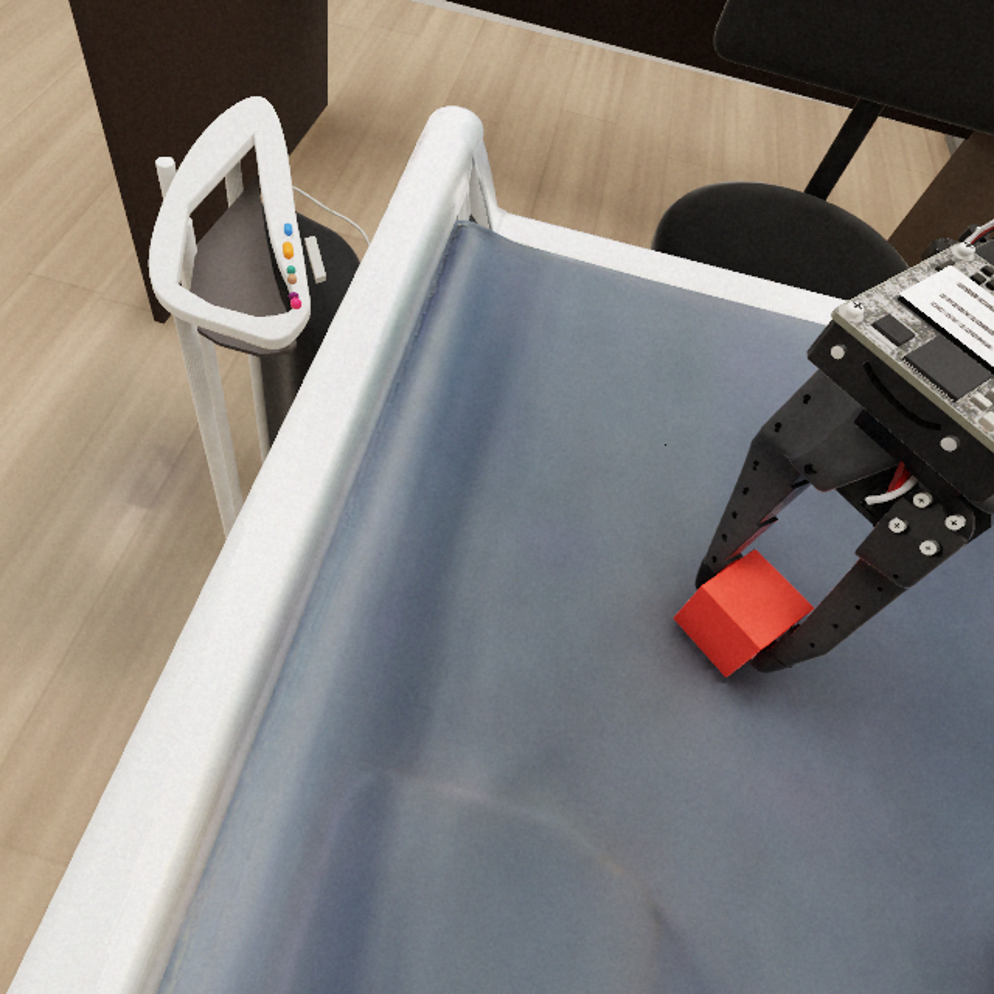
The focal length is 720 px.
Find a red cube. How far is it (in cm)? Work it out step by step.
Position in the image: (733, 634)
Opposite edges: (697, 645), (782, 577)
Apparent span = √((782 - 697)² + (645 - 577)²) = 109 px
Actual span ≈ 4.1 cm
Distance from the camera = focal length · actual span / apparent span = 720 · 4.1 / 109 = 27.1 cm
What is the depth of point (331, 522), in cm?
27.3
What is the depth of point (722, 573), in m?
0.27
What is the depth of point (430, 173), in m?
0.39
